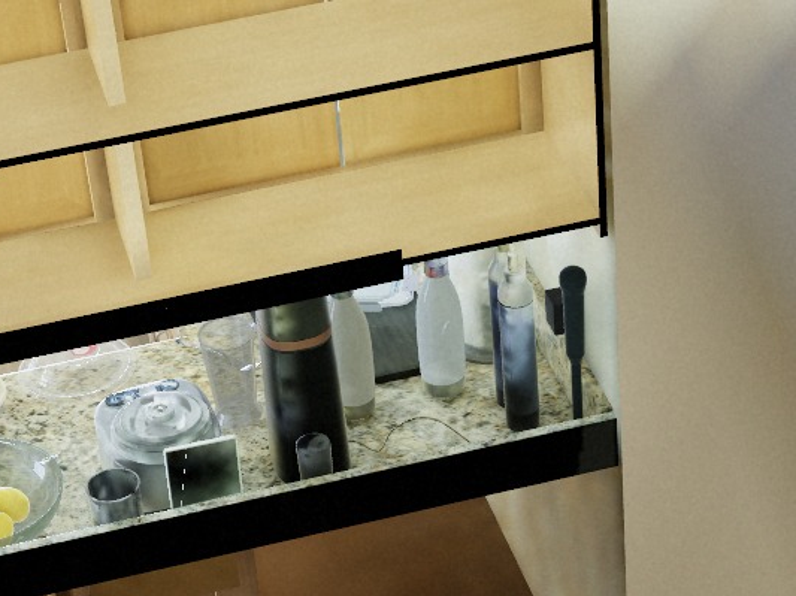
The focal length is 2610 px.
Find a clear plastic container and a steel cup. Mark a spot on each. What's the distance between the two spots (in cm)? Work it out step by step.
Clear plastic container: pixel (236, 342), depth ≈ 468.3 cm
Steel cup: pixel (111, 492), depth ≈ 441.3 cm
Offset in the image plane ≈ 32.1 cm
Depth offset = 468.3 − 441.3 = 27.0 cm
Total distance = √(offset in the image plane² + depth offset²) = √(32.1² + 27.0²) = 41.9 cm
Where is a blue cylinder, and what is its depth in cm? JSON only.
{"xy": [518, 298], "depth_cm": 442.5}
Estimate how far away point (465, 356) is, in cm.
478.4
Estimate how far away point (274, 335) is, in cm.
436.3
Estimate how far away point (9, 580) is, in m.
4.318
